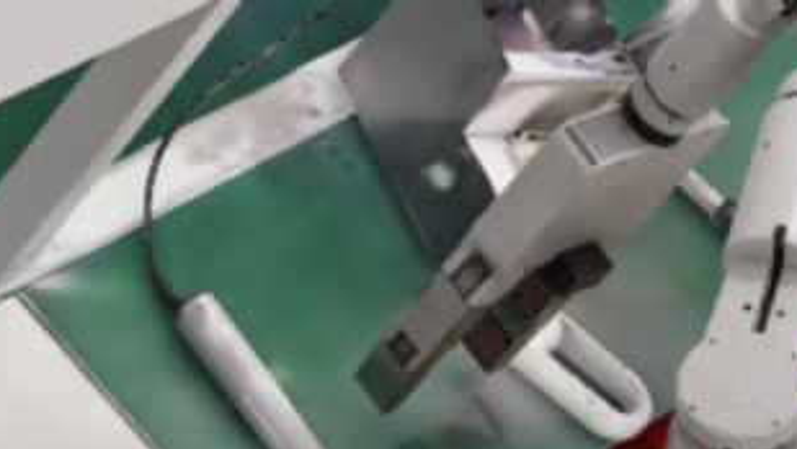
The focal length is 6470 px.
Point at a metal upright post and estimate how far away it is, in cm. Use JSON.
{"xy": [91, 125], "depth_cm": 435.0}
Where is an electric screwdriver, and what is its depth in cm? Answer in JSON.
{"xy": [210, 329], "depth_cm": 450.2}
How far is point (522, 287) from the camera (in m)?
4.480
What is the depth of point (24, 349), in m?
4.406
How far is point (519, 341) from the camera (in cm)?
451.5
